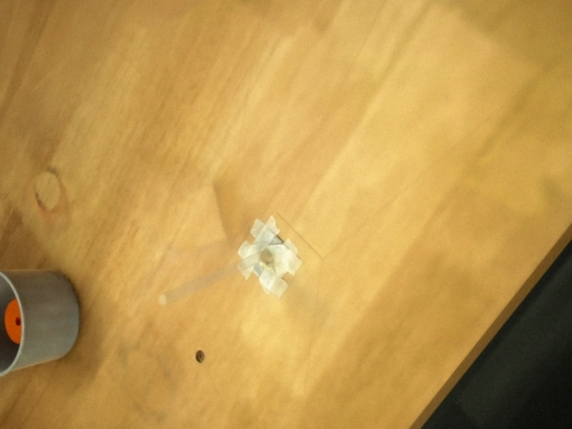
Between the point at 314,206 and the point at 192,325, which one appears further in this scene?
the point at 192,325

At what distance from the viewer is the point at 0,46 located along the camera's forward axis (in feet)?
2.63

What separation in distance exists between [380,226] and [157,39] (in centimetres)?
23.9

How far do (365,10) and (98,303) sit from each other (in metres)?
0.33

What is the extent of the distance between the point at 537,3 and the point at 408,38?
82 mm

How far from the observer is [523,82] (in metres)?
0.50

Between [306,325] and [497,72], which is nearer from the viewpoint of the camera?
[497,72]

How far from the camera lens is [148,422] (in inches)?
27.37

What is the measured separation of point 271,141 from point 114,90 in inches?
6.48

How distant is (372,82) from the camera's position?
0.56 meters

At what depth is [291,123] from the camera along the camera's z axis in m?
0.60

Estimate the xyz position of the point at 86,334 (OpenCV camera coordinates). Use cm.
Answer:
(-16.2, 9.8, 73.9)

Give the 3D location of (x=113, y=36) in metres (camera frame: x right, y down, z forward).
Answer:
(-0.136, -0.140, 0.711)

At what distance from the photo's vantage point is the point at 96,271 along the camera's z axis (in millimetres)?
730

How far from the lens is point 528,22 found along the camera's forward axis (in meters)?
0.50

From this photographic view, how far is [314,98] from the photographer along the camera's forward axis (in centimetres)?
59.2

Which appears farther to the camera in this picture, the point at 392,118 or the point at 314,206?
the point at 314,206
